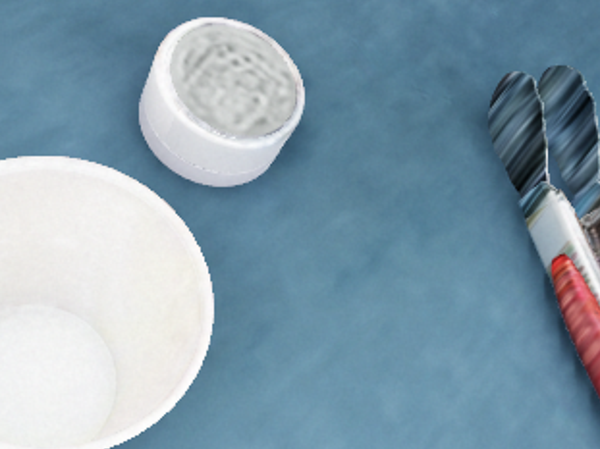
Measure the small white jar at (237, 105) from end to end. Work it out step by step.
Real size ≈ 5.8 cm
Opposite edges: (158, 52), (287, 138)
Size in pixels = sqrt((287 - 158)^2 + (138 - 52)^2) = 155 px
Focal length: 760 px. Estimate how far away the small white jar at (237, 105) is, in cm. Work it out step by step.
Depth = focal length * real size / size in pixels = 760 * 5.8 / 155 = 28.4 cm
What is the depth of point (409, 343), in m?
0.314
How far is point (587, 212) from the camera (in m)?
0.375
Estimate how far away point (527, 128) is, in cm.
35.9
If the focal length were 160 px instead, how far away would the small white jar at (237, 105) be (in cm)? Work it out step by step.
Depth = focal length * real size / size in pixels = 160 * 5.8 / 155 = 6.0 cm
